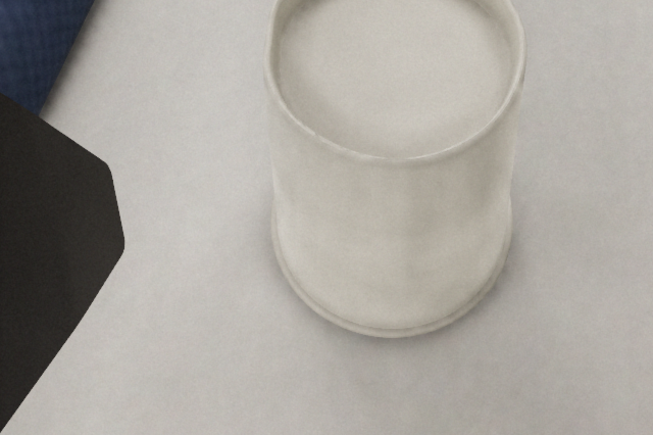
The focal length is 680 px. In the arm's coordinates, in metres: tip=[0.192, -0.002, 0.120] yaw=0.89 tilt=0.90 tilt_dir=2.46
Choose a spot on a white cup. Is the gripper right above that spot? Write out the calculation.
White cup: at (368, 224)
Going straight down, the gripper lands at: (405, 369)
Offset right in the picture ≈ -0.008 m
Offset up in the picture ≈ 0.019 m
Picture right, in the arm's axes = (cos(yaw), sin(yaw)) = (cos(0.89), sin(0.89)) = (0.629, 0.777)
Picture up, in the arm's axes = (-sin(yaw), cos(yaw)) = (-0.777, 0.629)
Move = offset right * picture right + offset up * picture up = -0.008 * (0.629, 0.777) + 0.019 * (-0.777, 0.629) = (-0.020, 0.006) m
Goal = tip + move = (0.192, -0.002) + (-0.020, 0.006) = (0.172, 0.004) m
Distance to move = sqrt((-0.020)^2 + 0.006^2) = 0.021 m
Lined up (within 0.02 m)? 0.021 >= 0.02, so no
